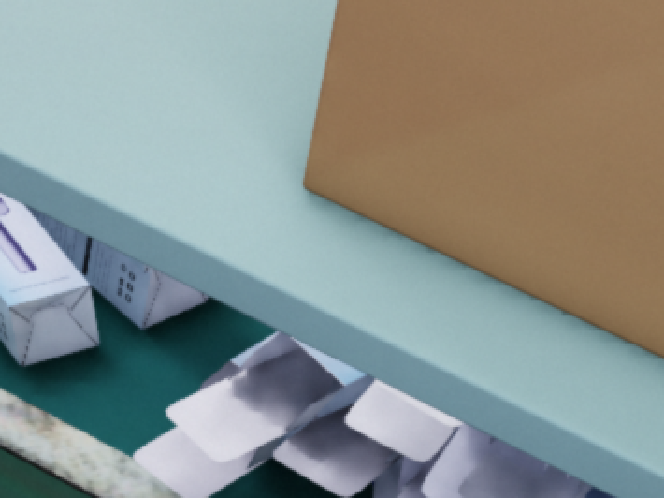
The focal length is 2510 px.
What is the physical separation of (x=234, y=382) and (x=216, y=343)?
0.125 metres

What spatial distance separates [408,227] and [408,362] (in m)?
0.065

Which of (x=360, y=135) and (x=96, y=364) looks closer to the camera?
(x=360, y=135)

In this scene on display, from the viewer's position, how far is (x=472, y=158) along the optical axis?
0.896 m

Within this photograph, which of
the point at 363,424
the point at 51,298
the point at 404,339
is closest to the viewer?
the point at 404,339

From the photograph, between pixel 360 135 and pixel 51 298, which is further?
pixel 51 298

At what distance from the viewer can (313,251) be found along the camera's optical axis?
0.916 metres

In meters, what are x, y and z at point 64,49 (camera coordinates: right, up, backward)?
(-0.106, 0.079, -0.995)

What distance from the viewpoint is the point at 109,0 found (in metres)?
1.029

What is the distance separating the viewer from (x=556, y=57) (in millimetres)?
858

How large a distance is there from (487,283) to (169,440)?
0.721m

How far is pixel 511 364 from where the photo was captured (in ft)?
2.896

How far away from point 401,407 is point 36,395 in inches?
10.51

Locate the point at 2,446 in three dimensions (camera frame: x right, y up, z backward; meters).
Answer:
(-0.209, -0.125, -1.586)

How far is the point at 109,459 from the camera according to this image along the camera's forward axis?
159.1 cm

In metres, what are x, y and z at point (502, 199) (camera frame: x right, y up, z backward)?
(0.061, 0.018, -0.898)

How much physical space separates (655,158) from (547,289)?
75mm

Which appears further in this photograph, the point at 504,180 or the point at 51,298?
the point at 51,298

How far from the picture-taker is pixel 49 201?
0.934 metres

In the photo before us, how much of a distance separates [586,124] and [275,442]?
29.88 inches

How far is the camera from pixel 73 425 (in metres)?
1.612

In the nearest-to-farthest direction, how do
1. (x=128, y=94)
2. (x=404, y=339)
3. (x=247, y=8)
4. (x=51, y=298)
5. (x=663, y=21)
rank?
(x=663, y=21) < (x=404, y=339) < (x=128, y=94) < (x=247, y=8) < (x=51, y=298)

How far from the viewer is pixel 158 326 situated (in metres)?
1.704
